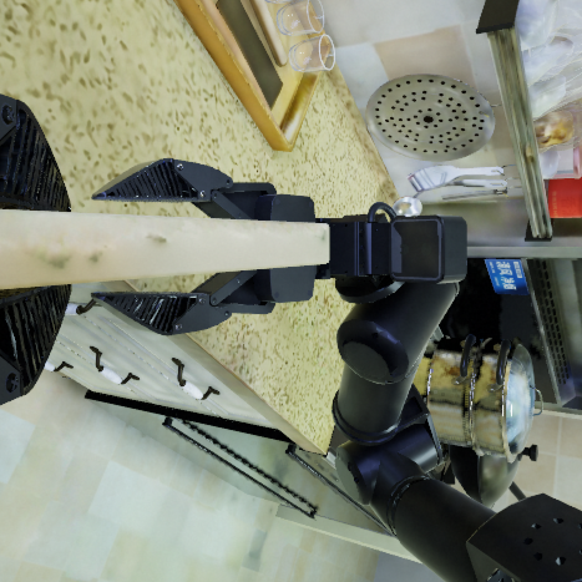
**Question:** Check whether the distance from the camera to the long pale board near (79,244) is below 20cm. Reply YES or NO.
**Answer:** YES.

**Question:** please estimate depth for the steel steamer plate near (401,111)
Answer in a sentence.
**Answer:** The steel steamer plate near (401,111) sits 109.8cm from the camera.

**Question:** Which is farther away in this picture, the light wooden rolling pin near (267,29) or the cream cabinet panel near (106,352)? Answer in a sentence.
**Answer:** Comparing how far the light wooden rolling pin near (267,29) and the cream cabinet panel near (106,352) are from the camera, the farther is the cream cabinet panel.

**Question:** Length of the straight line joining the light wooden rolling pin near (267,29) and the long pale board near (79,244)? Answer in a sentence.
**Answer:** Measured point to point, the light wooden rolling pin near (267,29) and the long pale board near (79,244) are 83.4cm apart.

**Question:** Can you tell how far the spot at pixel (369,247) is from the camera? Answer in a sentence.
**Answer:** The spot at pixel (369,247) appears at a camera distance of 45.0cm.

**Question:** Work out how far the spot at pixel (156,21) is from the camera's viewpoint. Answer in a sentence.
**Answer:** The depth at the spot at pixel (156,21) is 70.0cm.

